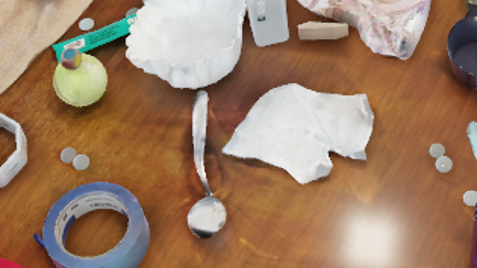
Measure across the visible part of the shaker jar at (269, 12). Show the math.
Physical span ≈ 4.6 cm
Edges: (248, 15), (285, 11)
Apparent span = √((285 − 248)² + (15 − 11)²) = 37 px
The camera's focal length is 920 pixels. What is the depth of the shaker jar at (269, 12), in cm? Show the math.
Depth = focal length × physical span / apparent span = 920 × 4.6 / 37 = 114.4 cm
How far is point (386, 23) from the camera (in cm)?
116.0
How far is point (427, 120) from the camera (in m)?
1.09
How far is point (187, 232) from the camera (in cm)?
101.5
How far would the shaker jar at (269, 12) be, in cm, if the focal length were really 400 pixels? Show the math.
Depth = focal length × physical span / apparent span = 400 × 4.6 / 37 = 49.7 cm
